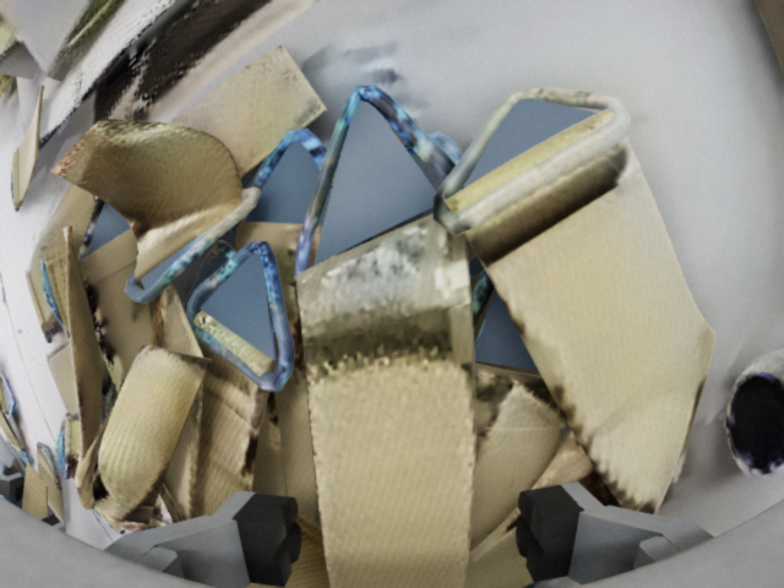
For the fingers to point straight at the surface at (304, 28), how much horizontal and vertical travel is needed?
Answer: left by 33mm, up by 142mm
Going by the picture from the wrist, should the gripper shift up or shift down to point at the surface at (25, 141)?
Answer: up
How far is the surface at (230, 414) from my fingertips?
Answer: 54mm
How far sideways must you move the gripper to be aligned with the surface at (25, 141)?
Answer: left by 232mm
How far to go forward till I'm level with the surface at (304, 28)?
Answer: 7mm
